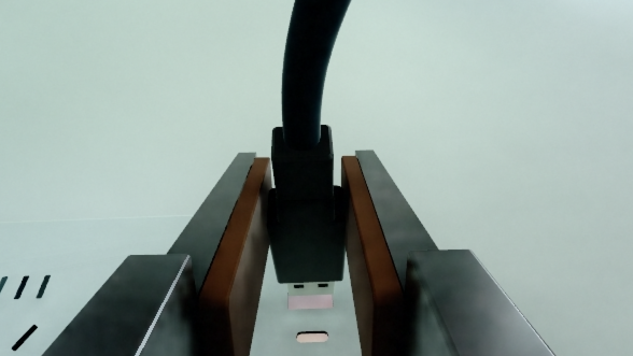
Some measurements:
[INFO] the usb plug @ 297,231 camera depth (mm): 76
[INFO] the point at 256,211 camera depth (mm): 62
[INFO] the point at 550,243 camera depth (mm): 125
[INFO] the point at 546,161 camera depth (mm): 146
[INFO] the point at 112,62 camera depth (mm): 189
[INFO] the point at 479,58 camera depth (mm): 186
